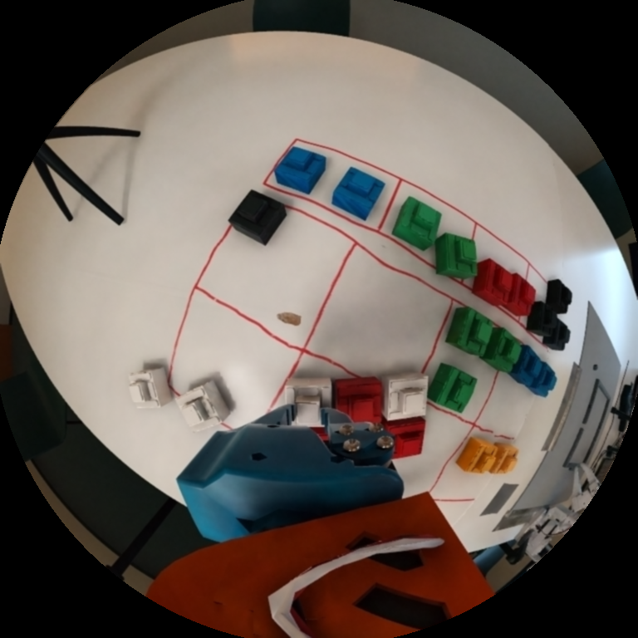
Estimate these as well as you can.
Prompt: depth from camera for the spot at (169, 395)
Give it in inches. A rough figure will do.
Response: About 7in from the camera.

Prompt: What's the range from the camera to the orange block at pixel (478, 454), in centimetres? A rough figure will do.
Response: About 15cm.

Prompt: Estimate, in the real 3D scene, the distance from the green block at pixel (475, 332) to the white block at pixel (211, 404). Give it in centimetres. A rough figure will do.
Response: I get 21cm.

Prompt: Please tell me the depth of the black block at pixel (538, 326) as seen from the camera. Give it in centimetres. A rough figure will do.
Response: 16cm.

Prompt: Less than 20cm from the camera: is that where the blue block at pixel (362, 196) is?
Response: yep

